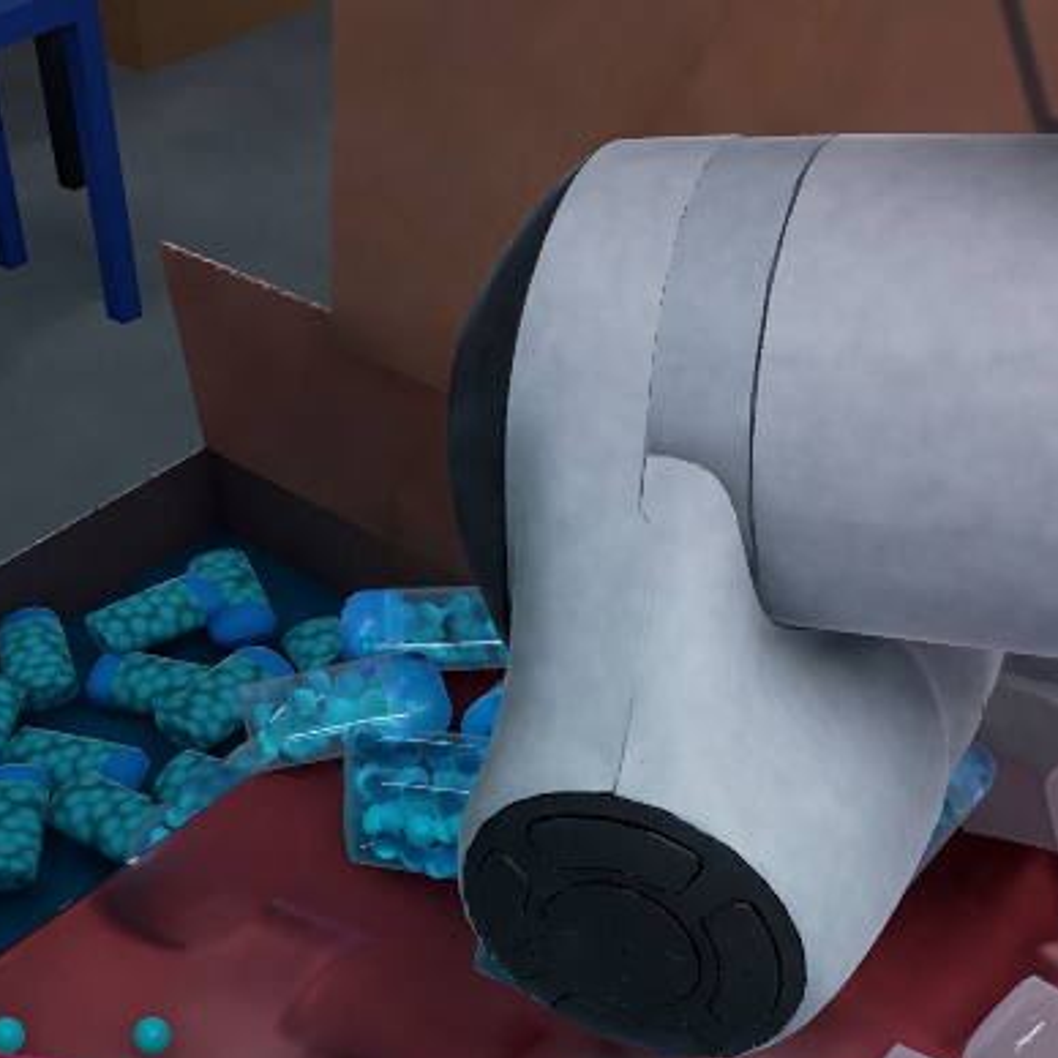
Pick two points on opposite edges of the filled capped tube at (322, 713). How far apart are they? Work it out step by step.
Actual size ≈ 5.5 cm
Endpoints: (245, 730), (403, 696)
Apparent size = √((403 − 245)² + (730 − 696)²) = 162 px
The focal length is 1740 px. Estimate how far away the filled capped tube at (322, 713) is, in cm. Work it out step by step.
Depth = focal length × actual size / apparent size = 1740 × 5.5 / 162 = 59.1 cm
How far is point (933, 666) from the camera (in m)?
0.388
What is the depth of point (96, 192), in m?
2.297
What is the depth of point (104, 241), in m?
2.340
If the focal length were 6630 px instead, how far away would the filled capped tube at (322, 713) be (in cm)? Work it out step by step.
Depth = focal length × actual size / apparent size = 6630 × 5.5 / 162 = 225.1 cm
